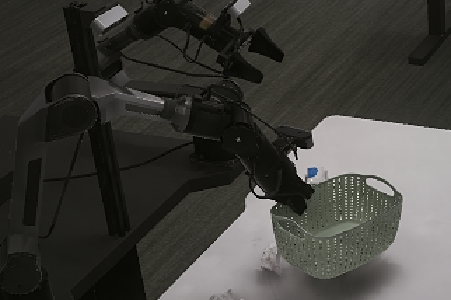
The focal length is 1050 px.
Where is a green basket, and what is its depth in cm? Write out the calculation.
Pixel: (317, 247)
Edges: (280, 253), (400, 193)
Size in the image = sqrt((400 - 280)^2 + (253 - 193)^2) = 134 px
True size ≈ 23.0 cm
Distance from the camera = focal length * true size / size in the image = 1050 * 23.0 / 134 = 180.2 cm
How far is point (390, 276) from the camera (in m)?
1.816
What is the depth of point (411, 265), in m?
1.842
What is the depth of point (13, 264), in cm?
160.1
